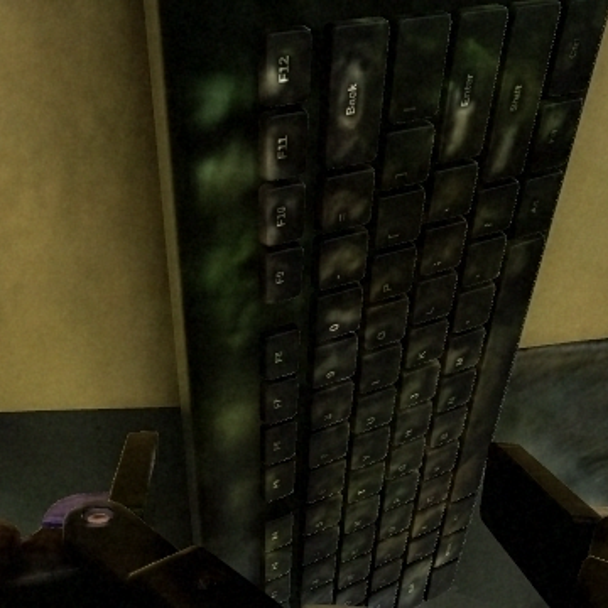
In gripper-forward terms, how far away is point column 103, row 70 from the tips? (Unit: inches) 0.7 inches in the pointing direction.
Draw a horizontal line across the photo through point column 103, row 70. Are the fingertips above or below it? The fingertips appear below point column 103, row 70 in the photo.
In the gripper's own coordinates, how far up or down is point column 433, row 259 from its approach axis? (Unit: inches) The gripper should go 1.8 inches up.
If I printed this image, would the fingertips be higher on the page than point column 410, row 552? Yes.
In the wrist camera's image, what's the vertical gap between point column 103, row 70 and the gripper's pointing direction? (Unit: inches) Target offset 3.9 inches up.
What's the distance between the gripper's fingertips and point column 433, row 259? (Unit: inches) I'd put it at 3.0 inches.
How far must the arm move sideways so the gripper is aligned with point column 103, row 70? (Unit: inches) Something like 2.2 inches left.
